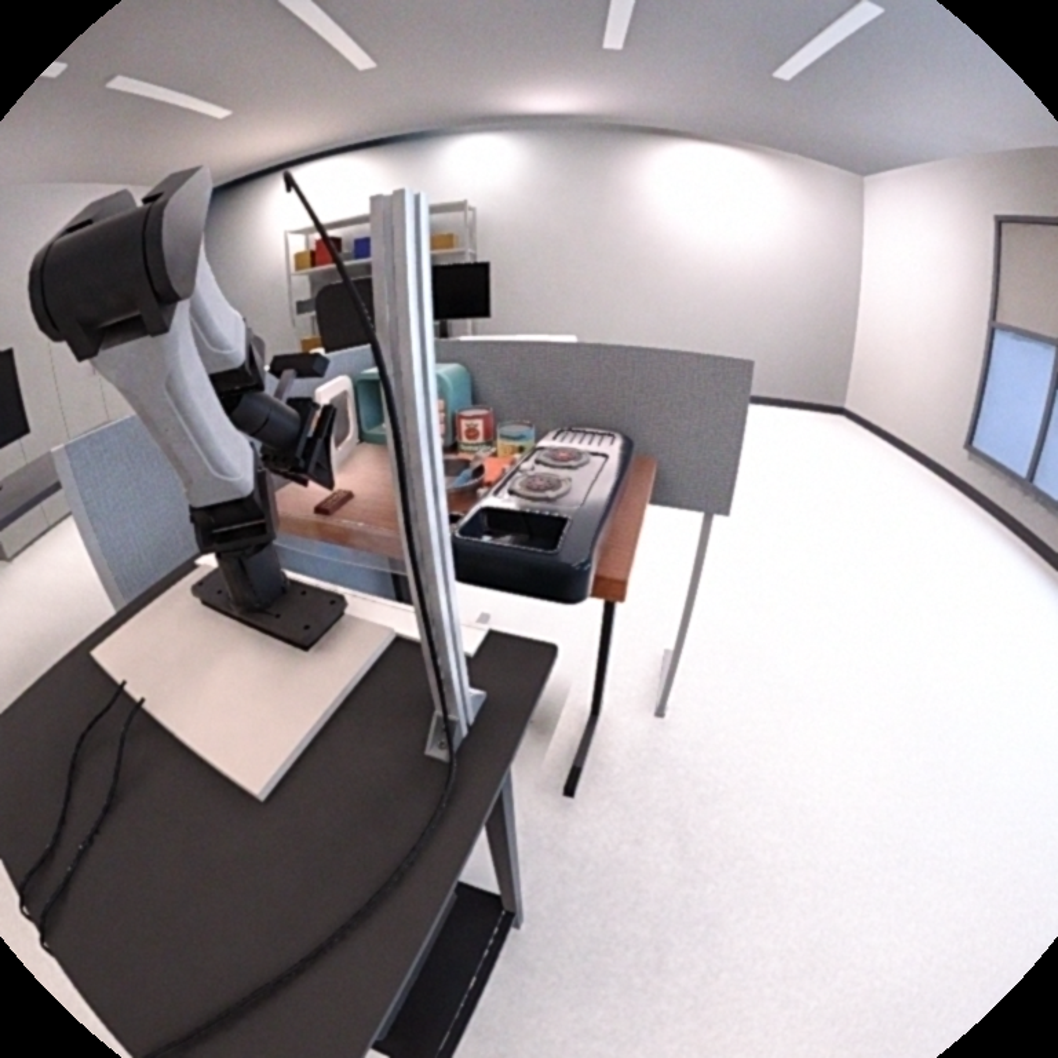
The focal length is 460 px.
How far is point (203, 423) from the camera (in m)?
0.263
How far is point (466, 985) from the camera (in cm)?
45.0
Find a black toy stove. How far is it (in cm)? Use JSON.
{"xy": [576, 498], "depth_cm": 56.7}
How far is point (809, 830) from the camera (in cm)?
77.8
